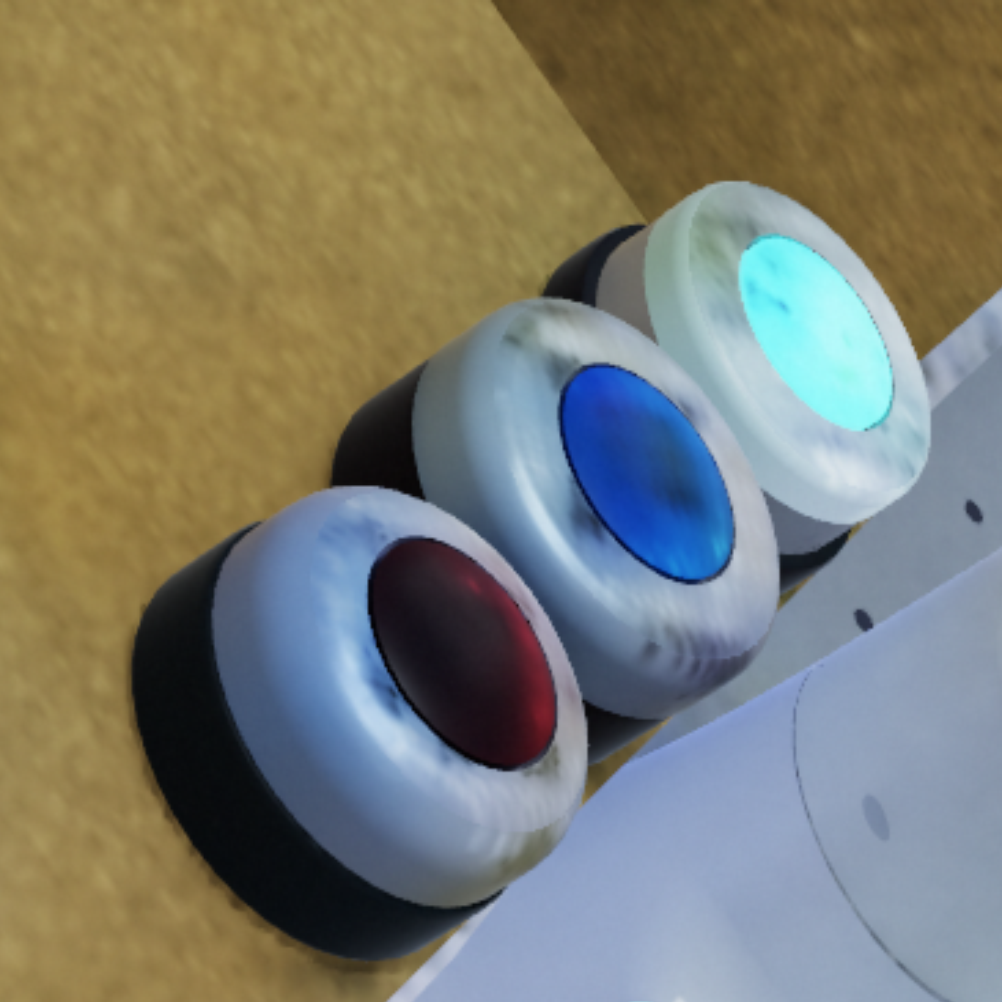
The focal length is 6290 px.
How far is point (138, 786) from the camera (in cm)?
96.1
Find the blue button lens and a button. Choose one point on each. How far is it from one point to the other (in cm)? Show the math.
Blue button lens: pixel (654, 514), depth: about 102.8 cm
Button: pixel (297, 665), depth: about 95.0 cm
Offset across the image: about 5.7 cm
Depth offset = 102.8 - 95.0 = 7.8 cm
Straight-line distance = sqrt(offset across the image^2 + depth offset^2) = sqrt(5.7^2 + 7.8^2) = 9.7 cm
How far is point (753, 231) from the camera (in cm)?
110.6
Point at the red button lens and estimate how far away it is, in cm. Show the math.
Position in the image: (435, 662)
Edges: (391, 549), (532, 759)
Size in the image = sqrt((532 - 391)^2 + (759 - 549)^2) = 253 px
True size: about 3.9 cm
Distance = focal length * true size / size in the image = 6290 * 3.9 / 253 = 97.0 cm
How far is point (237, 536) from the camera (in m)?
0.98
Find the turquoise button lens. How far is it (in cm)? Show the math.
Position in the image: (835, 352)
Edges: (757, 244), (875, 421)
Size in the image = sqrt((875 - 757)^2 + (421 - 244)^2) = 213 px
True size: about 3.7 cm
Distance = focal length * true size / size in the image = 6290 * 3.7 / 213 = 109.3 cm
